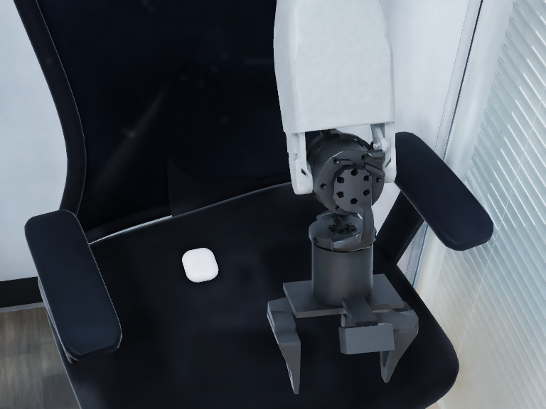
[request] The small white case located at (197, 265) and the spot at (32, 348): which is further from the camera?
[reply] The spot at (32, 348)
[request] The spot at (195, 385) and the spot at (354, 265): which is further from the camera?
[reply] The spot at (195, 385)
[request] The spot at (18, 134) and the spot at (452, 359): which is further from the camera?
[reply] The spot at (18, 134)
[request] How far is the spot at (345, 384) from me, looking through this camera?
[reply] ~1.39 metres
